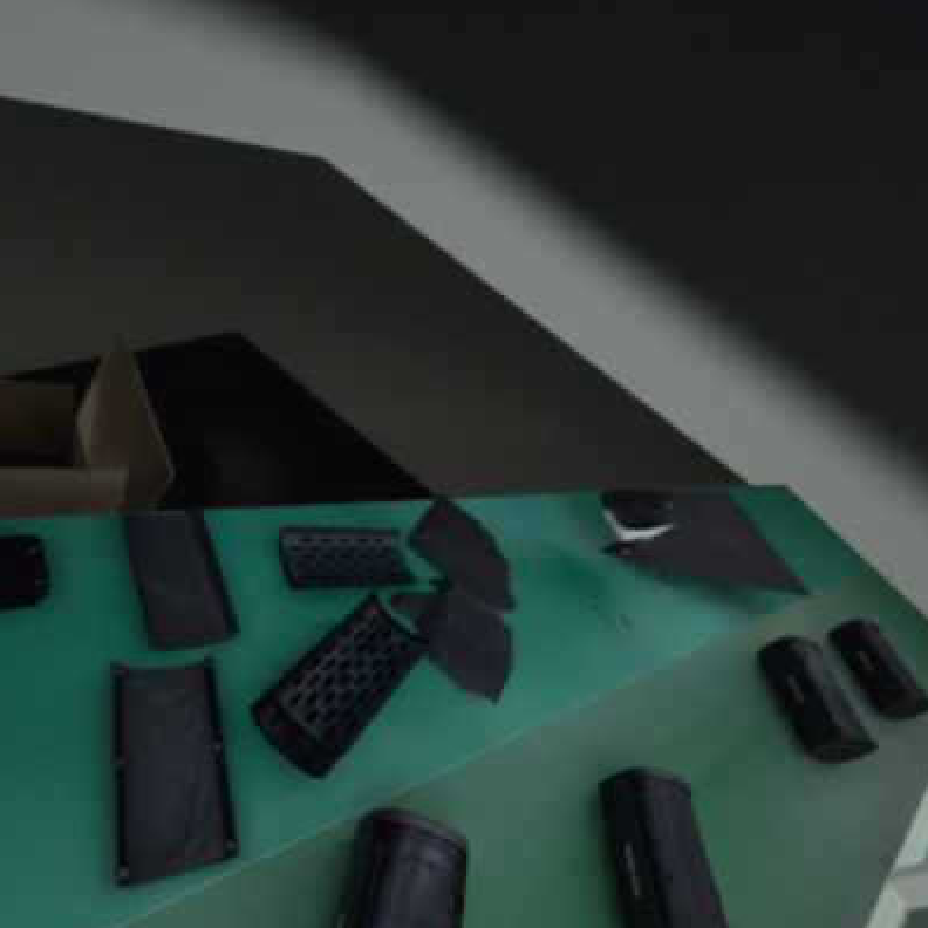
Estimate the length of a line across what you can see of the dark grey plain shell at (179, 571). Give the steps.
Physical size: about 9.0 cm
Edge pixels: (135, 581), (220, 562)
Apparent size = sqrt((220 - 135)^2 + (581 - 562)^2) = 87 px
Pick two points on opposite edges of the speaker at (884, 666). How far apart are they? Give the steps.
Physical size: about 10.6 cm
Edge pixels: (860, 685), (899, 656)
Apparent size = sqrt((899 - 860)^2 + (685 - 656)^2) = 49 px
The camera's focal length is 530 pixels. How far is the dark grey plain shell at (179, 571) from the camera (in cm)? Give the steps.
Depth = focal length * physical size / apparent size = 530 * 9.0 / 87 = 54.8 cm
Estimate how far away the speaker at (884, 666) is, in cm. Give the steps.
Depth = focal length * physical size / apparent size = 530 * 10.6 / 49 = 114.7 cm
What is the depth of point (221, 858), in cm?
43.7
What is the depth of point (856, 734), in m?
0.88
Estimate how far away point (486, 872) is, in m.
0.54
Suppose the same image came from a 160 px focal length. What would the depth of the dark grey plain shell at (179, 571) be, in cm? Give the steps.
Depth = focal length * physical size / apparent size = 160 * 9.0 / 87 = 16.6 cm
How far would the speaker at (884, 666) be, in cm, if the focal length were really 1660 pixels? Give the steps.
Depth = focal length * physical size / apparent size = 1660 * 10.6 / 49 = 359.1 cm
